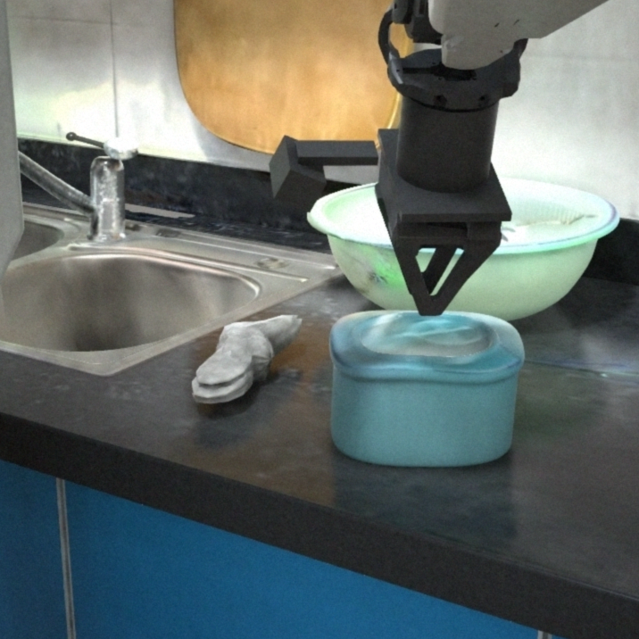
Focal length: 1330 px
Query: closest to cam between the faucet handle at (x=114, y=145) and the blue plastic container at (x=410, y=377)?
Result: The blue plastic container is in front.
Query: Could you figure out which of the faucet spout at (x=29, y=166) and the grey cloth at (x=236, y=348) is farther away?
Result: Farther: the faucet spout
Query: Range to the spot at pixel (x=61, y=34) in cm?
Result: Roughly 163.7 centimetres.
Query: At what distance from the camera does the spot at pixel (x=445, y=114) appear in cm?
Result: Roughly 76.0 centimetres from the viewpoint.
